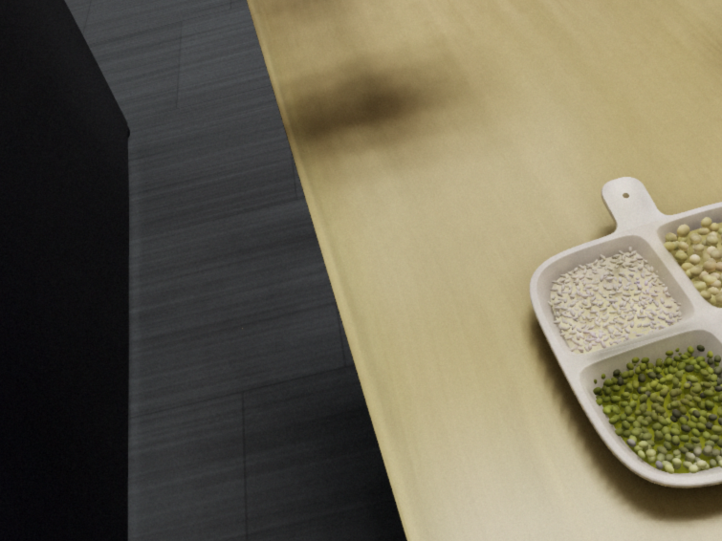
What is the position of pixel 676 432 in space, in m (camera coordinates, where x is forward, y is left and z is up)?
(0.347, -0.148, -0.076)

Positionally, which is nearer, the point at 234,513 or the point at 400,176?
the point at 400,176

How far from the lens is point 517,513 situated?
1.157ft

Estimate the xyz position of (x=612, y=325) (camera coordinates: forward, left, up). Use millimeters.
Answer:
(395, -133, -29)

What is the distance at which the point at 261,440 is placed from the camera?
1306mm

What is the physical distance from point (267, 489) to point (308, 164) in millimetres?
810

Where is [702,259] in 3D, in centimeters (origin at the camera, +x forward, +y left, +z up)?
(41.2, -18.9, 0.6)

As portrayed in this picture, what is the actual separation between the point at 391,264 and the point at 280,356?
38.35 inches

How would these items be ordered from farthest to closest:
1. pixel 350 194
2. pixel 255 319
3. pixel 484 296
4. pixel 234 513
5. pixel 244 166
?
pixel 244 166 → pixel 255 319 → pixel 234 513 → pixel 350 194 → pixel 484 296

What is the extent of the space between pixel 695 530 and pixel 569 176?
249 mm

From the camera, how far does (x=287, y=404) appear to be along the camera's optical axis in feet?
4.41

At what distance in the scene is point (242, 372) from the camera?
4.650ft

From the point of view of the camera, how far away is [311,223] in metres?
1.66

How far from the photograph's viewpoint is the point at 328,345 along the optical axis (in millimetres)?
1419

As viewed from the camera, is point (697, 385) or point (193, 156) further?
point (193, 156)

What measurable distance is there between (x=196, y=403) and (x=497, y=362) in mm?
1065

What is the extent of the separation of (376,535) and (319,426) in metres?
0.23

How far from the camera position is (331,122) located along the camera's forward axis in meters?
0.60

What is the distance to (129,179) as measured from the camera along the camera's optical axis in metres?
1.91

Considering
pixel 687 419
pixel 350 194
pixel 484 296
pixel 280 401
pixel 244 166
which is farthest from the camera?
pixel 244 166

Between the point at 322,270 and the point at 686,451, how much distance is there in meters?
1.24

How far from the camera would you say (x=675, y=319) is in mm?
390

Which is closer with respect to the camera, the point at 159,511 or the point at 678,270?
the point at 678,270
